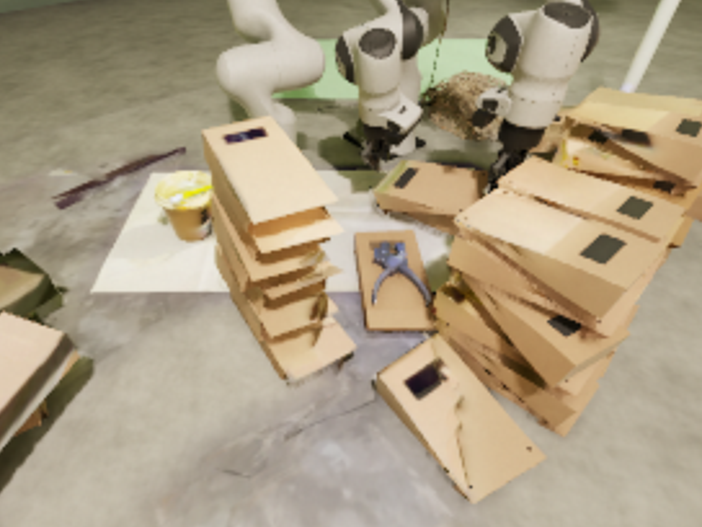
**Along the viewing direction, how far away is the point at (429, 21)? Reply in plain English.**
46.2 inches or so.

**Say how much deeper the point at (633, 42) sits than the point at (429, 236). Reply in plain English.**
45.9 inches.

**Compute the depth of the point at (517, 463) in camera coordinates. Reply in plain English.**
It's roughly 27.3 inches from the lens.

**Pick the nearer of the point at (161, 223) and the point at (605, 324). Reply in plain English.**
I'd say the point at (605, 324).

**Can you measure the point at (150, 238) to the point at (517, 463)? Reply in plain English.**
roughly 34.5 inches

